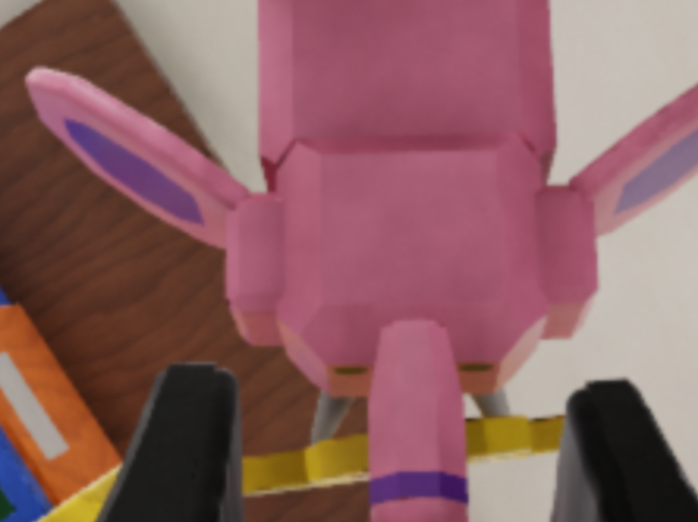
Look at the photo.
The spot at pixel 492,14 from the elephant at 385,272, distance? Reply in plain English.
Between the spot at pixel 492,14 and the elephant at 385,272, the distance is 32 mm.
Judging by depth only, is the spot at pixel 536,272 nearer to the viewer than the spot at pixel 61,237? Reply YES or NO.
YES
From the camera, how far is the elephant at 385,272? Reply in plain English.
The camera sees the elephant at 385,272 at a depth of 162 mm.
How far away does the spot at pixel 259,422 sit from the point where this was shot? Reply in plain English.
The range from the camera to the spot at pixel 259,422 is 305 mm.
